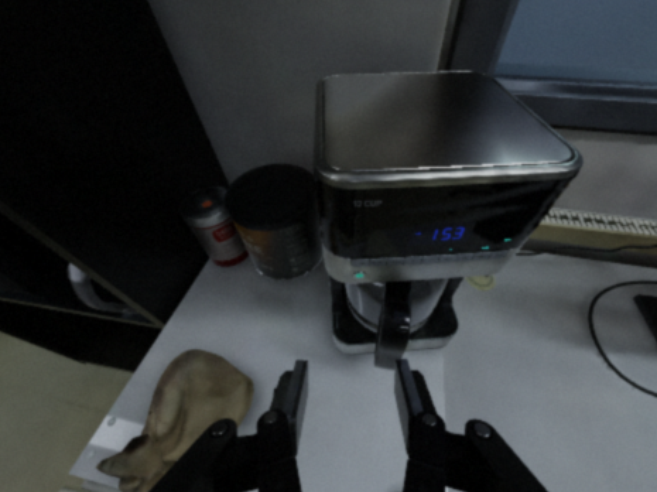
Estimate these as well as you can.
<question>The spot at (485, 58) is further than the spot at (24, 101) by how much (cm)? Return JSON.</question>
<answer>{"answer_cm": 11.3}</answer>
<question>Which sits further from the lens, the coffee canister located at (300, 250) or the spot at (7, 102)? Return JSON.</question>
<answer>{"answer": "coffee canister located at (300, 250)"}</answer>
<question>Could you estimate how far the spot at (332, 77) is from the camera (cm)? Return JSON.</question>
<answer>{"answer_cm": 28.4}</answer>
<question>How far does the camera sit from the spot at (368, 14) (cm)? Return JSON.</question>
<answer>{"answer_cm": 33.3}</answer>
<question>Guess how far the spot at (247, 460) is from the lens. Use cm. Return JSON.</question>
<answer>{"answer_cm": 11.2}</answer>
<question>Let me know the depth of the spot at (341, 36). Use cm. Return JSON.</question>
<answer>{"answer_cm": 36.1}</answer>
